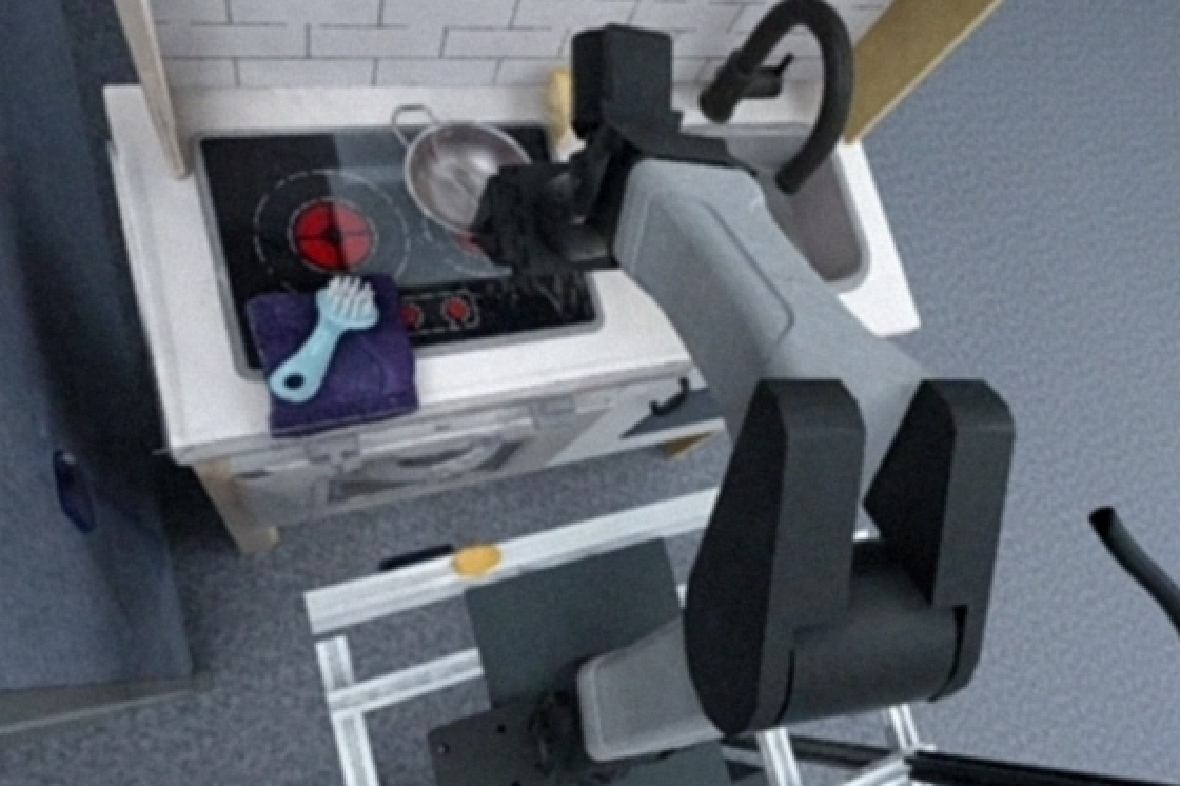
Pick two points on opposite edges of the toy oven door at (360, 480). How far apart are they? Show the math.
Real span ~ 33.5 cm
Edges: (242, 503), (575, 439)
Apparent span = sqrt((575 - 242)**2 + (503 - 439)**2) = 339 px
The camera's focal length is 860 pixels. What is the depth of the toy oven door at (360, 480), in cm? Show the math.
Depth = focal length * real span / apparent span = 860 * 33.5 / 339 = 85.0 cm
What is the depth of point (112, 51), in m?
1.24
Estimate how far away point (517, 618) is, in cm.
63.8
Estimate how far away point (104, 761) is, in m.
1.04
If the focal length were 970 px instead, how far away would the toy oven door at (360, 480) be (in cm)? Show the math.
Depth = focal length * real span / apparent span = 970 * 33.5 / 339 = 95.9 cm
